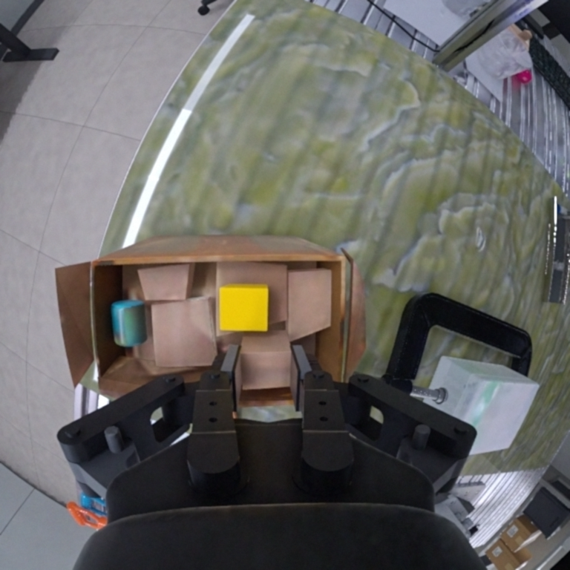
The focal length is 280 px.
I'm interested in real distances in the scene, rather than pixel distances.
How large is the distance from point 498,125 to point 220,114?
16.39 inches

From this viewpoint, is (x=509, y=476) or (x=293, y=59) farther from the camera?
(x=509, y=476)

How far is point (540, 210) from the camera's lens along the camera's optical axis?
12.80 inches

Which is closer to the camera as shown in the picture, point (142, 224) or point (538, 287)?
point (142, 224)

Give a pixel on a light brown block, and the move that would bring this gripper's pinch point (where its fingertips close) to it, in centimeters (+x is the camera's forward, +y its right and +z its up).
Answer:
(257, 371), offset (-0.5, -0.4, -0.2)

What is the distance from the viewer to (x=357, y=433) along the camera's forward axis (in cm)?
10.2

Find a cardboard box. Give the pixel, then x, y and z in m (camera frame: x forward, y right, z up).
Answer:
[122, 373], at (0.163, -0.112, -0.061)

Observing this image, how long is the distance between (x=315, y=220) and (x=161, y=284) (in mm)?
179

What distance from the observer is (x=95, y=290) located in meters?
0.15

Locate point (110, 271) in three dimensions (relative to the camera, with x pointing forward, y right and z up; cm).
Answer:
(16.8, -12.1, 1.0)

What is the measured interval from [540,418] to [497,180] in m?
0.56

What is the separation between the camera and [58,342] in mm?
981

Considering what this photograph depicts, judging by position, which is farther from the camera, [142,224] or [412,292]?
[412,292]

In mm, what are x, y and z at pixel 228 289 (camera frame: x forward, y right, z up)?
(152, -31, -3)

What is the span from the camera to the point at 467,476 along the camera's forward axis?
1.271 feet

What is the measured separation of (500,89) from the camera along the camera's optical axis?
0.946 feet

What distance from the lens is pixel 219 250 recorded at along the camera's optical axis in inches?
6.94

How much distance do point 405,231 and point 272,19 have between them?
33.1cm

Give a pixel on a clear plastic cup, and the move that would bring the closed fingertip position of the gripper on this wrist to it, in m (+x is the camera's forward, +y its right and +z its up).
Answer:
(505, 59), offset (0.078, 0.352, 0.394)

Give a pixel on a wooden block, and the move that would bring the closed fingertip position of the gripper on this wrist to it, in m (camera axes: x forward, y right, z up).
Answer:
(168, 288), offset (0.018, -0.064, 0.043)

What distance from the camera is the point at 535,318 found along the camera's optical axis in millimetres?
350
